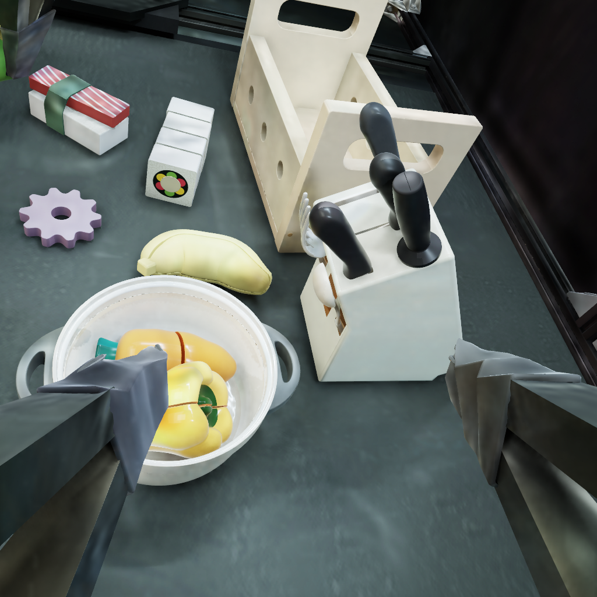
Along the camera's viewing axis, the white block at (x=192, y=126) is 44.3 centimeters out.
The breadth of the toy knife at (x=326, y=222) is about 1.4 centimeters.
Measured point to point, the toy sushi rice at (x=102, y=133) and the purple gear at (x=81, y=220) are 9.0 centimeters apart.
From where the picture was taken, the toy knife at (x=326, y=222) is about 24.4 centimeters away.
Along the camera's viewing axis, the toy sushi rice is 43.0 centimeters out.
